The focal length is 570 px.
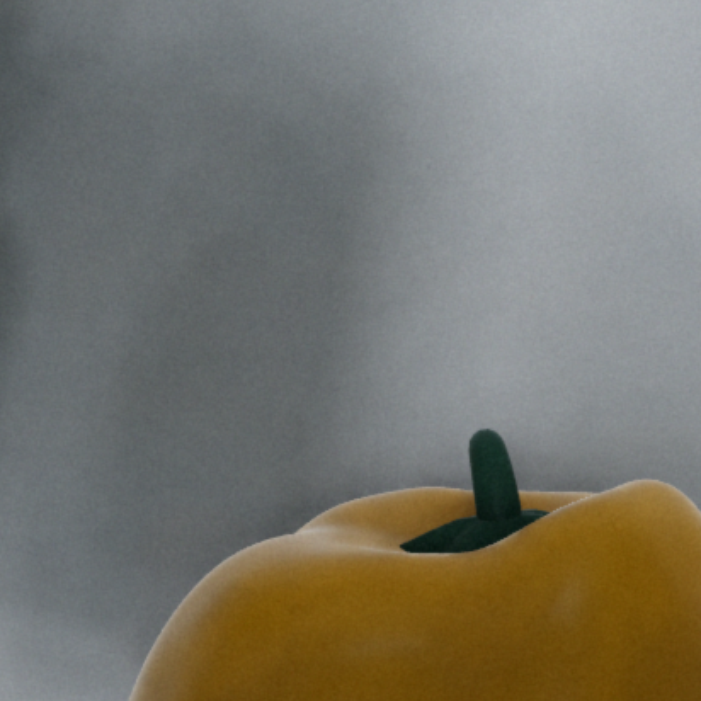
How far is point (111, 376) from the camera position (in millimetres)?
124

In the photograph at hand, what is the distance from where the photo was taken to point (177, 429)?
12.0cm

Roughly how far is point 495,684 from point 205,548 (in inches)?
3.49

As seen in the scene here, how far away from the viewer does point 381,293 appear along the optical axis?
4.54 inches

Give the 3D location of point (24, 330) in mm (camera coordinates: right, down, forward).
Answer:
(-61, -1, 130)

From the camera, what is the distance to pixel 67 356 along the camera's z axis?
12.7 cm

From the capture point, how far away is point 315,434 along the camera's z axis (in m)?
0.113

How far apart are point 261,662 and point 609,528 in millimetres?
28

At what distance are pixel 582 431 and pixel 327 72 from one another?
8.5cm

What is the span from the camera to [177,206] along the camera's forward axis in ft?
0.418

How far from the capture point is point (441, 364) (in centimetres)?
11.0

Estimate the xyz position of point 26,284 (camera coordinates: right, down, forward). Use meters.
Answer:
(-0.060, -0.010, 0.132)

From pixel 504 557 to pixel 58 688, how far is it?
112 mm

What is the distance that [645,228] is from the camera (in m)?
0.106

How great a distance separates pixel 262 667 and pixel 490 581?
0.018 m

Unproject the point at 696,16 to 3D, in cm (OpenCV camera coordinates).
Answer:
(6.7, -6.3, 11.1)

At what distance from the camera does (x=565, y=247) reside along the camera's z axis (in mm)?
109

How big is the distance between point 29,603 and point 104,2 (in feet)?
0.388
